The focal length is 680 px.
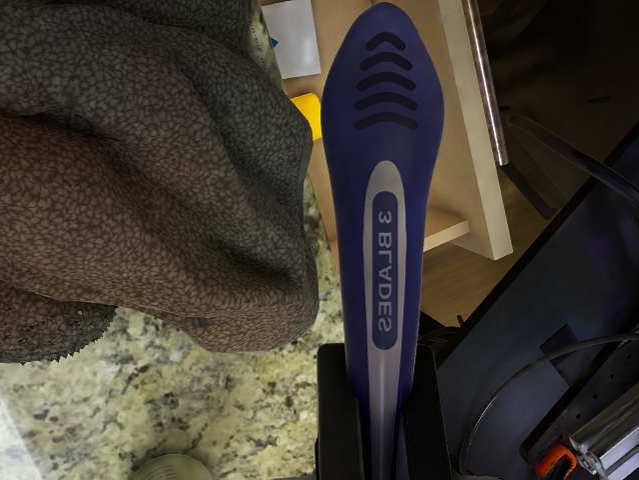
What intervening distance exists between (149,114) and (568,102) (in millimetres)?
1156

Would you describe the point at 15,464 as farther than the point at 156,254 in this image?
Yes

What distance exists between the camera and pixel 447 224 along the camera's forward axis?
20.80 inches

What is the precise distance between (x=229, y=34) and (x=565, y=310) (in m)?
0.435

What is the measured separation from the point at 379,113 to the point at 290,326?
0.247 meters

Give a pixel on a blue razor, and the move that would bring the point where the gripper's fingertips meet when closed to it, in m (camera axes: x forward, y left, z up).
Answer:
[367, 146], offset (-0.025, 0.002, 0.042)

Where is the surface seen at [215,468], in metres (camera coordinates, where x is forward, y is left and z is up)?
(0.410, 0.063, -0.138)

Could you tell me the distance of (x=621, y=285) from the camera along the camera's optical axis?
65.5 centimetres

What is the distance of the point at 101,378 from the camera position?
14.67 inches

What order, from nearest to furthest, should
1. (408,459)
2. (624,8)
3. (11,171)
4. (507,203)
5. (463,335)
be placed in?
(408,459) < (11,171) < (463,335) < (624,8) < (507,203)

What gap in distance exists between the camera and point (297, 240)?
33.2cm

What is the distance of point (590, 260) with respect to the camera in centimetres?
63.4

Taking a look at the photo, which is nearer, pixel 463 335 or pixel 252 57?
pixel 252 57

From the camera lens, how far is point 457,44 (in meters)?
0.461

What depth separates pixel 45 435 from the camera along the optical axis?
36.8 cm

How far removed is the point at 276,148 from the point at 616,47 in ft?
3.800

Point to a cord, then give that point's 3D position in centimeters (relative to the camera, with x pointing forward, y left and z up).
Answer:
(472,430), at (60.3, -13.5, -16.8)

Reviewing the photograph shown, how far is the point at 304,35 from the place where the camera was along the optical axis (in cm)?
51.1

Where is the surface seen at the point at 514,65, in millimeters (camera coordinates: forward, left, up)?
(1217, -348, 310)
